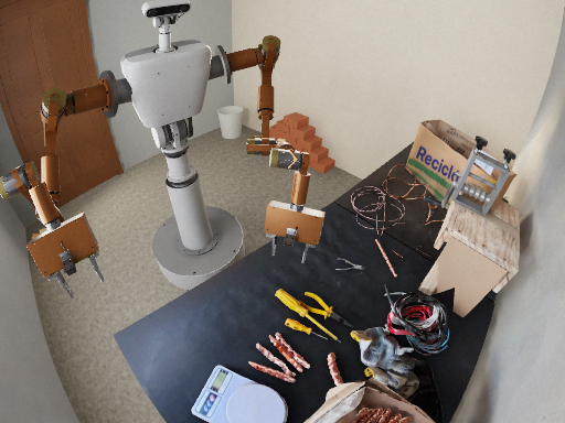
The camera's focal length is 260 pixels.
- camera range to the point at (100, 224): 76.2 inches
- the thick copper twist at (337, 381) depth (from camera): 21.8 inches
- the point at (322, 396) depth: 21.3 inches
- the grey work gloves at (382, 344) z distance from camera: 24.9 inches
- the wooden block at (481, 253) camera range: 22.0 inches
